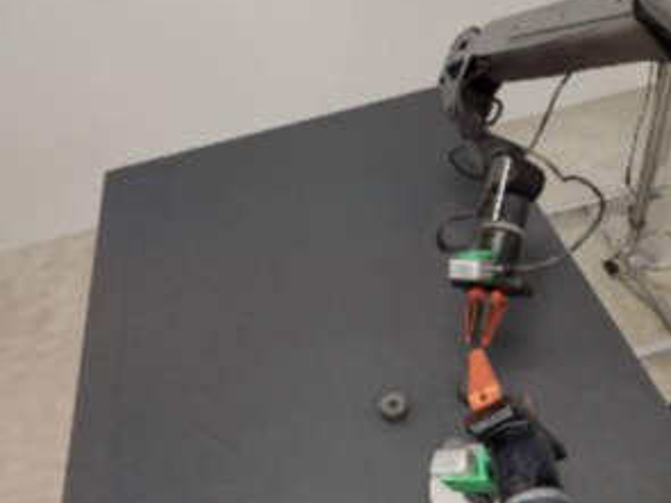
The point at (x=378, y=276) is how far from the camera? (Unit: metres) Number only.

1.163

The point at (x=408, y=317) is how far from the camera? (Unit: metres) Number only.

1.075

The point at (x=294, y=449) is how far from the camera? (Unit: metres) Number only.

0.930

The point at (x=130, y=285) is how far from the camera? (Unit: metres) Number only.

1.284

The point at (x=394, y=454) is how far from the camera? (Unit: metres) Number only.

0.889

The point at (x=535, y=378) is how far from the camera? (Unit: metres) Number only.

0.932

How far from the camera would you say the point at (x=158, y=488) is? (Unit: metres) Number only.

0.930

